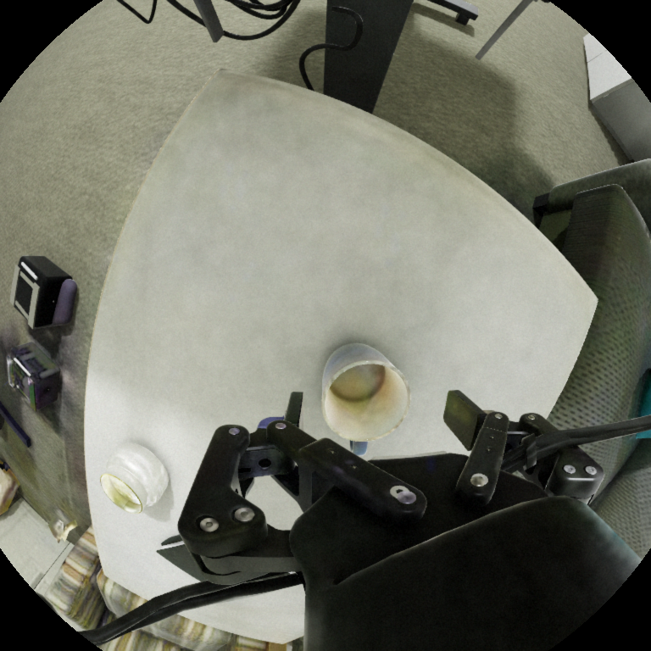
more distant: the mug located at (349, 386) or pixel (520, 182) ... Pixel (520, 182).
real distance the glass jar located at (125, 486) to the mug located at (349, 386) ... 28.7 cm.
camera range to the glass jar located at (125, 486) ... 21.5 cm.
